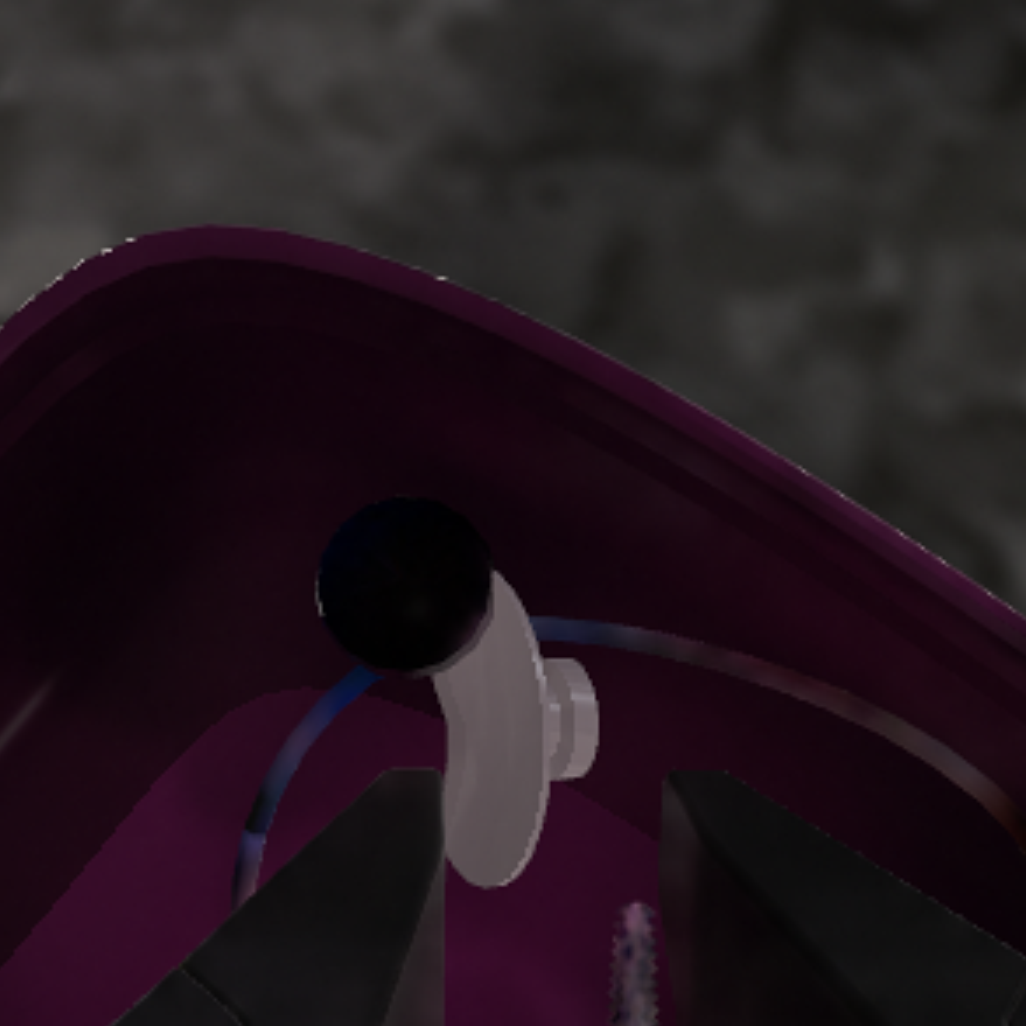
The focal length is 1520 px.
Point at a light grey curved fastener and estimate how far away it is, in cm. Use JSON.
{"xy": [498, 723], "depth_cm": 11.6}
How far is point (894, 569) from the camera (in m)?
0.098
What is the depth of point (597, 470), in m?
0.109
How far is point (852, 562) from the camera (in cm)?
10.1
